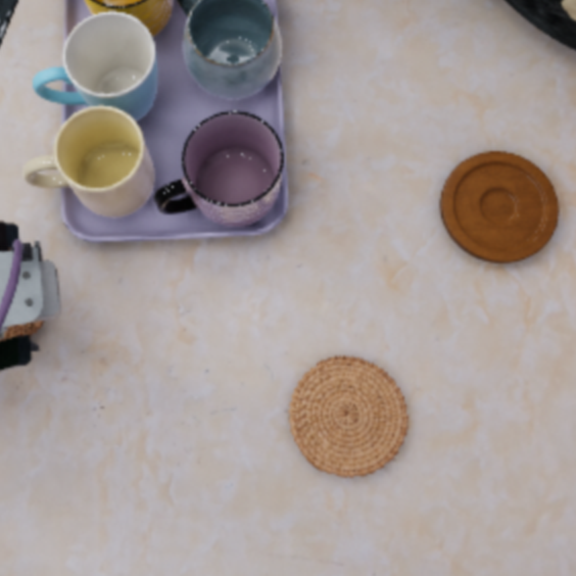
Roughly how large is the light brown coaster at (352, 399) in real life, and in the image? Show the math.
True size ~ 10.6 cm
Edges: (332, 473), (365, 359)
Size in pixels = sqrt((365 - 332)**2 + (473 - 359)**2) = 119 px
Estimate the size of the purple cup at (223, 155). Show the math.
True size ~ 10.5 cm
Edges: (211, 220), (232, 110)
Size in pixels = sqrt((232 - 211)**2 + (220 - 110)**2) = 112 px
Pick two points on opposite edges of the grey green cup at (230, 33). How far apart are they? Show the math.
True size ~ 8.8 cm
Edges: (184, 42), (277, 26)
Size in pixels = sqrt((277 - 184)**2 + (42 - 26)**2) = 94 px
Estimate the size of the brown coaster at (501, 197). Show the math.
True size ~ 11.4 cm
Edges: (439, 207), (559, 207)
Size in pixels = 559 - 439 = 120 px
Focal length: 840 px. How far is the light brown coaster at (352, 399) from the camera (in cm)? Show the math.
Distance = focal length * true size / size in pixels = 840 * 10.6 / 119 = 74.8 cm
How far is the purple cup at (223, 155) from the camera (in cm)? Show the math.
Distance = focal length * true size / size in pixels = 840 * 10.5 / 112 = 78.8 cm
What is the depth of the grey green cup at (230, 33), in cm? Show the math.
Distance = focal length * true size / size in pixels = 840 * 8.8 / 94 = 78.6 cm
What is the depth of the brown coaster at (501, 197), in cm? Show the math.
Distance = focal length * true size / size in pixels = 840 * 11.4 / 120 = 79.8 cm
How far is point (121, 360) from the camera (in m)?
0.797
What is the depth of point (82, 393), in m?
0.791
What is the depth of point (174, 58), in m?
0.873
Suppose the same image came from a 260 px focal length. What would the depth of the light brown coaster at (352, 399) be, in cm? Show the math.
Distance = focal length * true size / size in pixels = 260 * 10.6 / 119 = 23.2 cm
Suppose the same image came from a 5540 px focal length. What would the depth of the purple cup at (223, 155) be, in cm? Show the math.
Distance = focal length * true size / size in pixels = 5540 * 10.5 / 112 = 519.4 cm
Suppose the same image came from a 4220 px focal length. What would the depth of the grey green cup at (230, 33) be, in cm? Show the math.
Distance = focal length * true size / size in pixels = 4220 * 8.8 / 94 = 395.1 cm
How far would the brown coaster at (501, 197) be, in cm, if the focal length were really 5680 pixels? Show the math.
Distance = focal length * true size / size in pixels = 5680 * 11.4 / 120 = 539.6 cm
